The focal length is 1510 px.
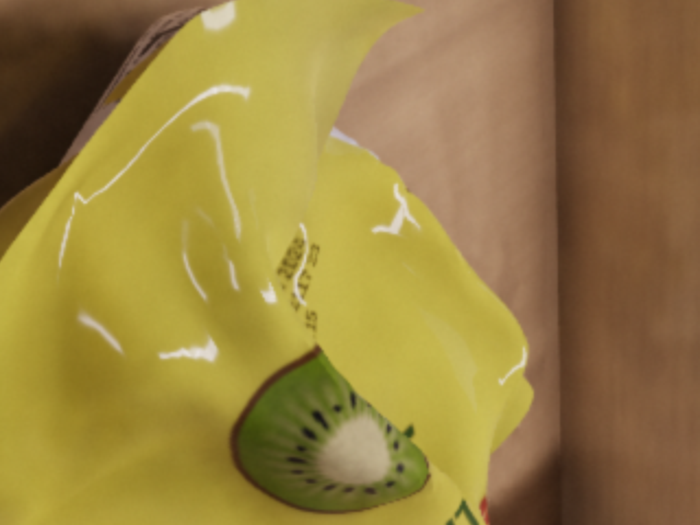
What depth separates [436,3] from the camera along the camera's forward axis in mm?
294

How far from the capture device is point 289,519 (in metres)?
0.214

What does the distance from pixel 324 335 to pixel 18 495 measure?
79 millimetres

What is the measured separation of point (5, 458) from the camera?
0.174 m

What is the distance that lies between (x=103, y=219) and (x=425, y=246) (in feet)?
0.323

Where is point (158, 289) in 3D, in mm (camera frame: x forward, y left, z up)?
(181, 23, -3)

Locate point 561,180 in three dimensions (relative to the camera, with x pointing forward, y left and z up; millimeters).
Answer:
(349, -47, 19)

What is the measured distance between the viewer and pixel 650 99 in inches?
12.76

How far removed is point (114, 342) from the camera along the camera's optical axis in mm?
179

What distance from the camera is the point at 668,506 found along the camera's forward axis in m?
0.375

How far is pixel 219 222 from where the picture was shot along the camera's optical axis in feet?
0.595

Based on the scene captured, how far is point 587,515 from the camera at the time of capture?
39.4cm

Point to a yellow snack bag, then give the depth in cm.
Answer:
(235, 469), 20.2 cm

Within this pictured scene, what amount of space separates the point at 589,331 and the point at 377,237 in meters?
0.114
